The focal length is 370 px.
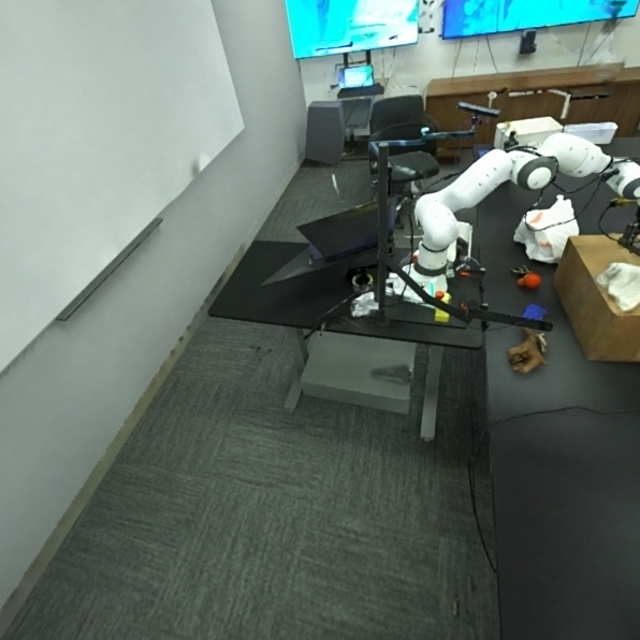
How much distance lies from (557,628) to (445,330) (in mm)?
891

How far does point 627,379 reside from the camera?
4.635 feet

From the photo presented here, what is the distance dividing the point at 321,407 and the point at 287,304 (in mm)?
877

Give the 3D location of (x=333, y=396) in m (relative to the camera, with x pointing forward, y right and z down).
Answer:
(2.190, 0.082, 0.432)

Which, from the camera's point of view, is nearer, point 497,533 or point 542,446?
point 497,533

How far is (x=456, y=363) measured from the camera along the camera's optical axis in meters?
2.419

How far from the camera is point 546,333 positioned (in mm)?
1600

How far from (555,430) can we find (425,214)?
0.870 meters

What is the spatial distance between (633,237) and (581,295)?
0.268 meters

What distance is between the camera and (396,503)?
75.71 inches

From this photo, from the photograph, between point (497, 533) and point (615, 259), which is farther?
point (615, 259)

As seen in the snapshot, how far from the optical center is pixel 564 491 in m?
1.198

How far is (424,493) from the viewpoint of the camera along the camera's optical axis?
193.6 cm

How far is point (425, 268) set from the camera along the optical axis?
4.882 feet

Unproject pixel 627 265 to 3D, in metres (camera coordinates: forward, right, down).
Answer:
(1.391, 1.135, -0.206)

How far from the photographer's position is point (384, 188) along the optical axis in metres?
1.113

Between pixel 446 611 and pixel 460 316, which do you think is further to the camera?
pixel 446 611
